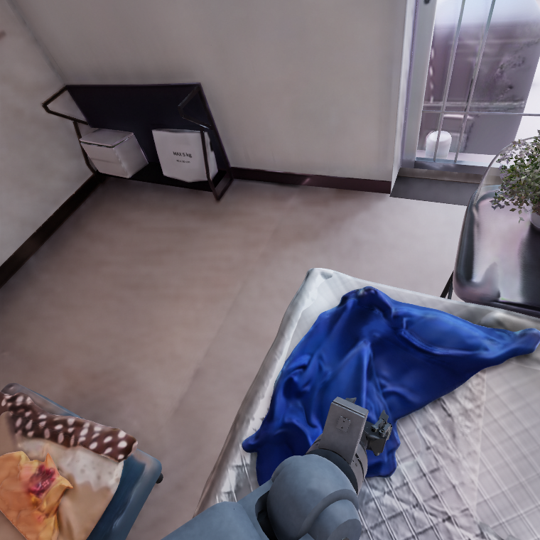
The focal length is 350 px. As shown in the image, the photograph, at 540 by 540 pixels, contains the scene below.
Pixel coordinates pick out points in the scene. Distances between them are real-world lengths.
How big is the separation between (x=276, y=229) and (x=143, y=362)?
1071mm

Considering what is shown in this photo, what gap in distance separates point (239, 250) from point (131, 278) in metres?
0.700

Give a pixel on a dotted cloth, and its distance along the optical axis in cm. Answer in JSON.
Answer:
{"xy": [121, 445], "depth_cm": 119.6}

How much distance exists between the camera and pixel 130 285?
2.151 metres

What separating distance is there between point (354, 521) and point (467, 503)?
0.422 m

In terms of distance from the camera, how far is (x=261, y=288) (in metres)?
1.925

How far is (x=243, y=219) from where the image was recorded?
2.301 meters

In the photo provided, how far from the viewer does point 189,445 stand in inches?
58.94

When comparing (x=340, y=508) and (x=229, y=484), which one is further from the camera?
(x=229, y=484)

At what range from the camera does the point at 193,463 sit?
1448 mm

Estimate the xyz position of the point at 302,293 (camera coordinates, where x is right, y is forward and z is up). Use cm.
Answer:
(8.9, 97.0, -6.3)

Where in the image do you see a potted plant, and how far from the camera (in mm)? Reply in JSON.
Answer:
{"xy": [537, 188], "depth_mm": 842}

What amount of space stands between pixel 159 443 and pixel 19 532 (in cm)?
53.6

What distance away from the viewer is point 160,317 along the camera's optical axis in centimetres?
195.3

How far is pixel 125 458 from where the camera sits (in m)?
1.182

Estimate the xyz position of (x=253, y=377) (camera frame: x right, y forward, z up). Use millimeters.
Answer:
(-77, 1621, -495)

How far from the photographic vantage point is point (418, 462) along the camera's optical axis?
676 mm

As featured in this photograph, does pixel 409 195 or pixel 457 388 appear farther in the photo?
pixel 409 195
